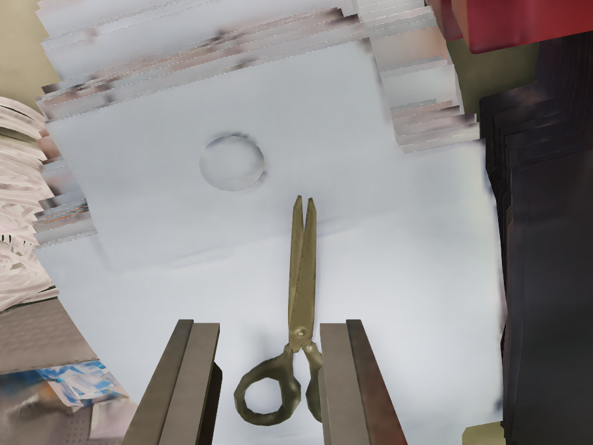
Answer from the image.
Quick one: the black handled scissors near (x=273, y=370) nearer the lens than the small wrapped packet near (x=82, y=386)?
Yes
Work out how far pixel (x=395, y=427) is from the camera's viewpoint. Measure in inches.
4.6 inches
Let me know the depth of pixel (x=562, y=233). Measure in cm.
23.9 centimetres
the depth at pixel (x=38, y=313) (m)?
0.365 metres
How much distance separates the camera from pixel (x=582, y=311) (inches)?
10.6 inches
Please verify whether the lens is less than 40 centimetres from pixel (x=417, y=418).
Yes
